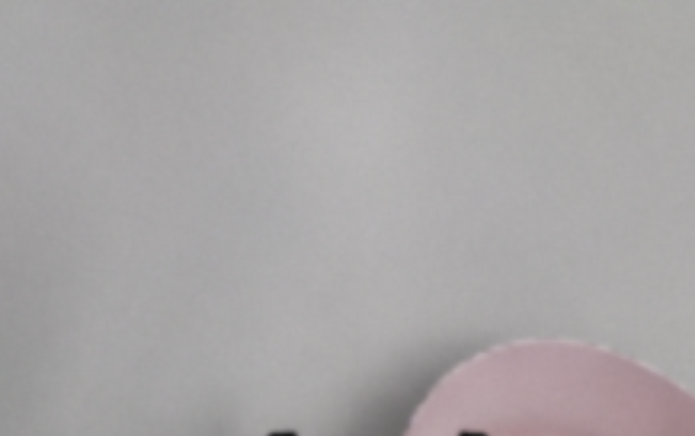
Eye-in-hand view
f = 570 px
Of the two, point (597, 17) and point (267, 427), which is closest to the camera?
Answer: point (267, 427)
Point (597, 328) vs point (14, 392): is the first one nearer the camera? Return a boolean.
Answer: false
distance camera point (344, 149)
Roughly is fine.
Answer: 28 cm
